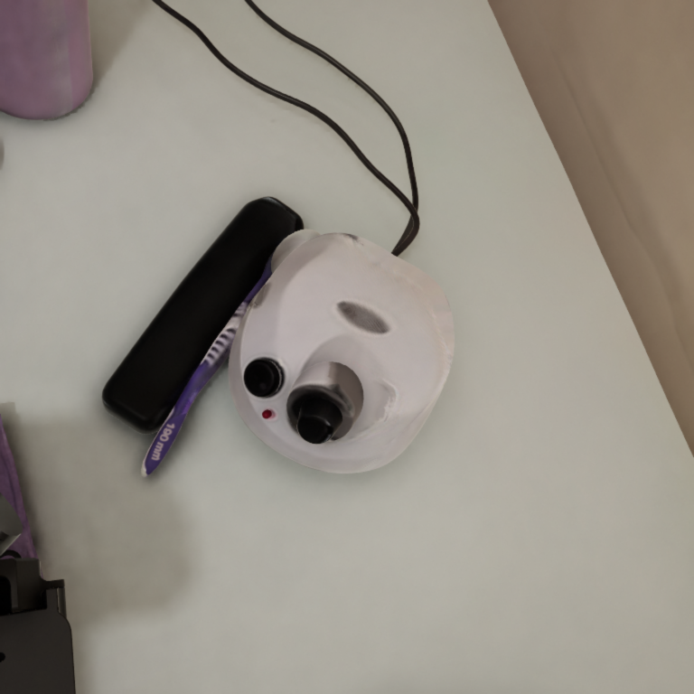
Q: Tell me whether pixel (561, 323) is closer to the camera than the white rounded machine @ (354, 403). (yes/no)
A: No
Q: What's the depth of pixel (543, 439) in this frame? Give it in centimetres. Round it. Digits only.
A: 58
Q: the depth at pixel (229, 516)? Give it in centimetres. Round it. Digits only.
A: 51
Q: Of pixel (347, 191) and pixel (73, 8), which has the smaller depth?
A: pixel (73, 8)
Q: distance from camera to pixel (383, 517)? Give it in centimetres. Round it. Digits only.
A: 53
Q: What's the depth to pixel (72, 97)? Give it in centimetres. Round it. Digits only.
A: 58
